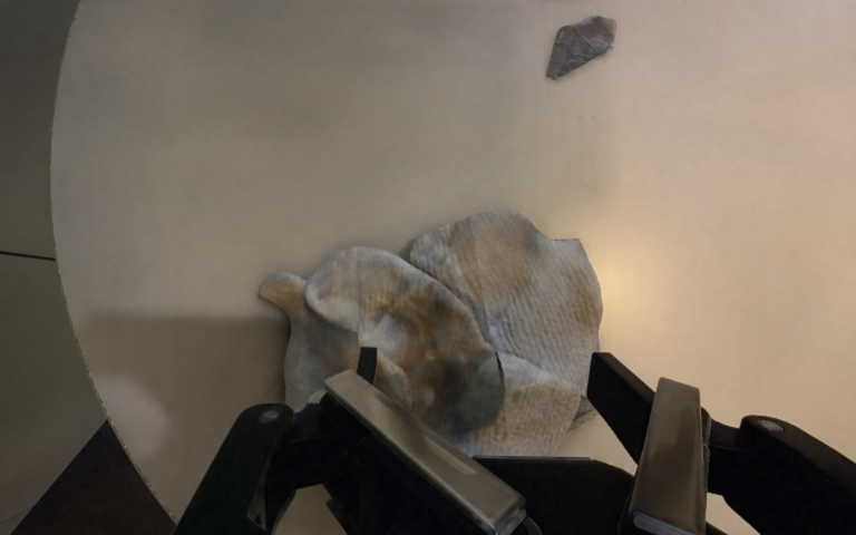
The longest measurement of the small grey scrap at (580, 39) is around 6.4 cm.
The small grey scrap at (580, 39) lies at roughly 30.3 cm from the camera.
